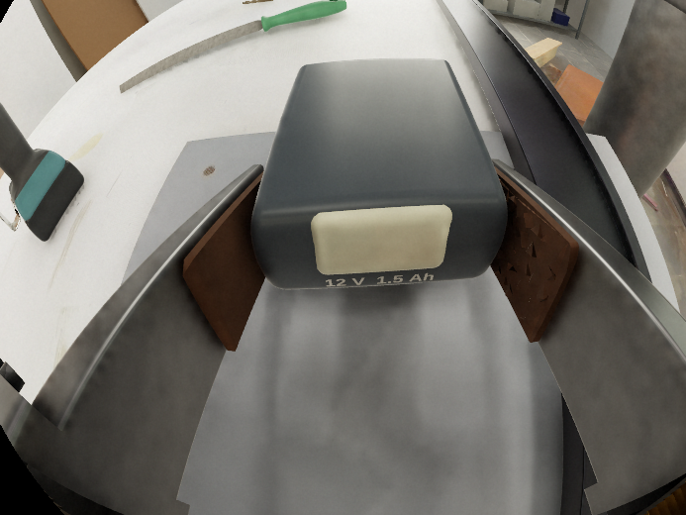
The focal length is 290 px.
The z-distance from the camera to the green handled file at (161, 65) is 9.9 inches.
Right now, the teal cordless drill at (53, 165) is 10.0 inches from the gripper tips.
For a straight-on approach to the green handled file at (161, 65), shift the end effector 10.0 inches to the left and 3.3 inches up.
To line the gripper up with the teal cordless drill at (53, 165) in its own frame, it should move 9.7 inches to the left and 0.7 inches up.
